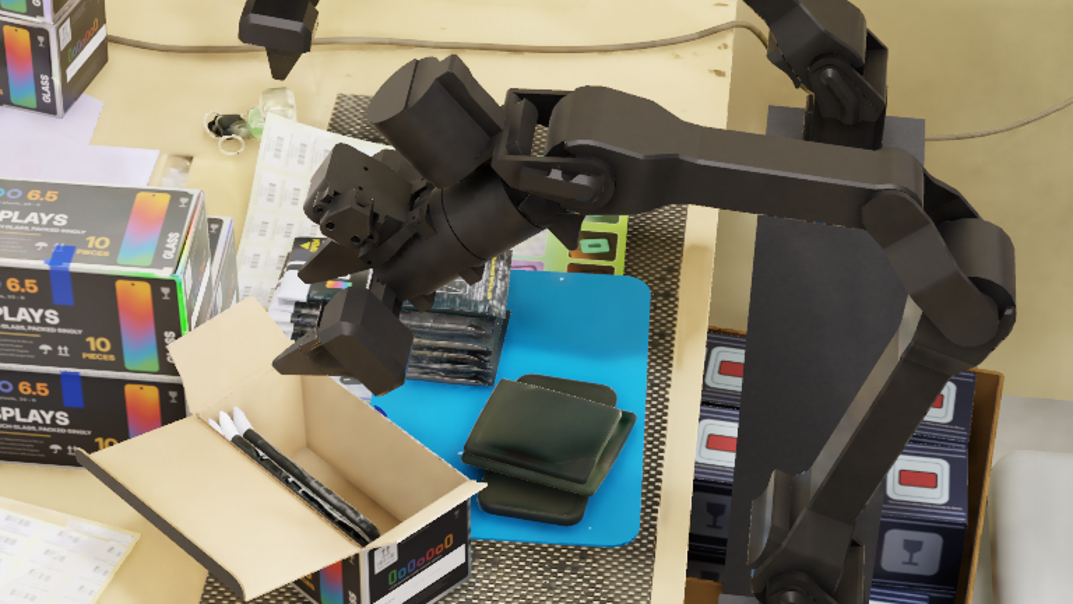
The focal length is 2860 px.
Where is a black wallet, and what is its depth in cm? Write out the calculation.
Pixel: (510, 439)
Endpoints: (477, 419), (617, 455)
Size in pixels = sqrt((617 - 477)**2 + (455 - 419)**2) = 145 px
Real size ~ 11.0 cm
Distance = focal length * real size / size in pixels = 2860 * 11.0 / 145 = 217.0 cm
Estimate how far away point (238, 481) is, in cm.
200.4
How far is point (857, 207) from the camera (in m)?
1.733
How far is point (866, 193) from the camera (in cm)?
172.5
